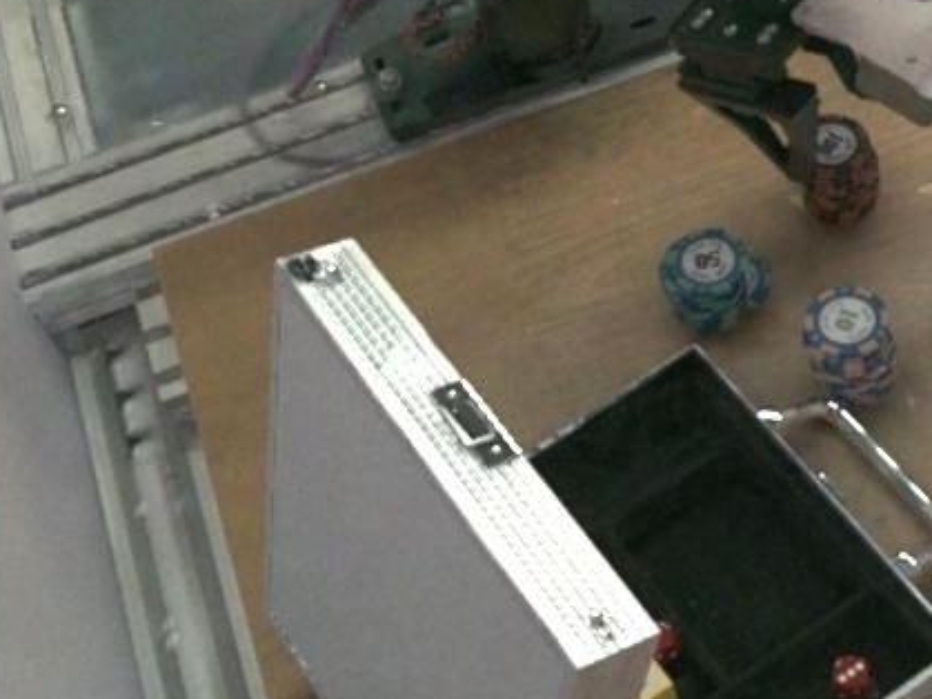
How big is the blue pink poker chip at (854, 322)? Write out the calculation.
Actual size ≈ 3.9 cm
Endpoints: (805, 322), (889, 322)
Size in pixels = 889 - 805 = 84 px
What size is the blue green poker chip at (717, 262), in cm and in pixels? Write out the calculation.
Actual size ≈ 4.0 cm
Endpoints: (667, 262), (749, 262)
Size in pixels = 749 - 667 = 82 px
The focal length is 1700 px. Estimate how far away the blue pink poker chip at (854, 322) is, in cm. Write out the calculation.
Distance = focal length · actual size / size in pixels = 1700 · 3.9 / 84 = 78.9 cm
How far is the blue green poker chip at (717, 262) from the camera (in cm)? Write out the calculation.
Distance = focal length · actual size / size in pixels = 1700 · 4.0 / 82 = 82.9 cm
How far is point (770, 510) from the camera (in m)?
0.789
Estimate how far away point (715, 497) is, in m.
0.797
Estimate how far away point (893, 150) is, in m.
0.894
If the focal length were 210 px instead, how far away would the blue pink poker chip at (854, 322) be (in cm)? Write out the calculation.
Distance = focal length · actual size / size in pixels = 210 · 3.9 / 84 = 9.8 cm
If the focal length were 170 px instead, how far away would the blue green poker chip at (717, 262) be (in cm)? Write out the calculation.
Distance = focal length · actual size / size in pixels = 170 · 4.0 / 82 = 8.3 cm
